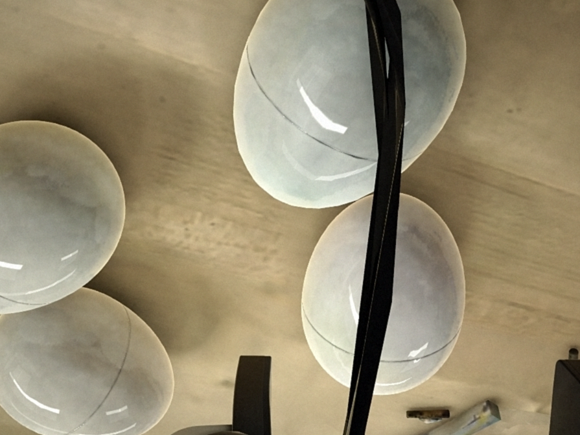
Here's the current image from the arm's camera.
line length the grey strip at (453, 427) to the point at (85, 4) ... 206 mm
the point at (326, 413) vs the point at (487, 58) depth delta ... 107 mm
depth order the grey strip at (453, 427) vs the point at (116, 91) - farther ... the grey strip at (453, 427)
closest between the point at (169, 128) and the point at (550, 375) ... the point at (169, 128)
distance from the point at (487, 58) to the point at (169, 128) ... 83 mm
